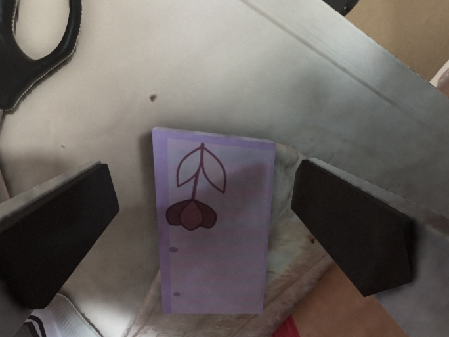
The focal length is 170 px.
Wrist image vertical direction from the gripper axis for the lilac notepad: down
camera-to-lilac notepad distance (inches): 4.3
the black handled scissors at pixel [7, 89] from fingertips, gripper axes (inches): 3.6 to the left, then 1.5 up, then 1.1 forward
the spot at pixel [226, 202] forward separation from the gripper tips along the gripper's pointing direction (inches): 0.8
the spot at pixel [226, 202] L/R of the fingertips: right
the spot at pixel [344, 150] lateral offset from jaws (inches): 3.5 to the right
